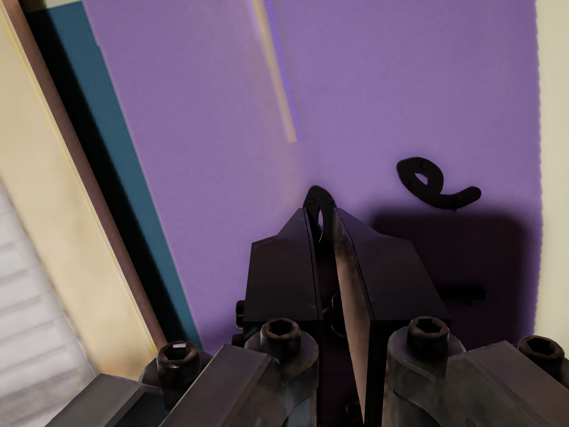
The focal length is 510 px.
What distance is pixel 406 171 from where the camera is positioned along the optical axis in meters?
0.132

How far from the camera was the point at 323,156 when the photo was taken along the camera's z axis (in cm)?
13.1

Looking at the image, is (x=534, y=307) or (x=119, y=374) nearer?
(x=119, y=374)

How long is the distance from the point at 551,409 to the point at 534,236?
0.105 meters

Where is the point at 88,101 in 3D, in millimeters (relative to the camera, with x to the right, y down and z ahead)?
(-47, -27, 122)

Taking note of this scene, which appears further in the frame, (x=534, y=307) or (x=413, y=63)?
(x=534, y=307)

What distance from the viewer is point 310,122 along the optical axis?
0.421 feet

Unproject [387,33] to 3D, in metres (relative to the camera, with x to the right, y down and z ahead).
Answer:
(0.025, -0.044, 0.125)

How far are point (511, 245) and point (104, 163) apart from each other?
0.364ft

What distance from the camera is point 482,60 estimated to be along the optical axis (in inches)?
5.06

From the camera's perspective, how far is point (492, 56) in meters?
0.129

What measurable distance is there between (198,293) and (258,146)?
43 mm

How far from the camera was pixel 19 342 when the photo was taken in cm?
11.8

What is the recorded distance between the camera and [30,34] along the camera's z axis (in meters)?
0.113

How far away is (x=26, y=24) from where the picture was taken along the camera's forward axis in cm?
11.2

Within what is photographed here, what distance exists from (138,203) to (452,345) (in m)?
0.089

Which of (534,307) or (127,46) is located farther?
(534,307)

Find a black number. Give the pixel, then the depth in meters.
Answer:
(405, 169), 0.131 meters
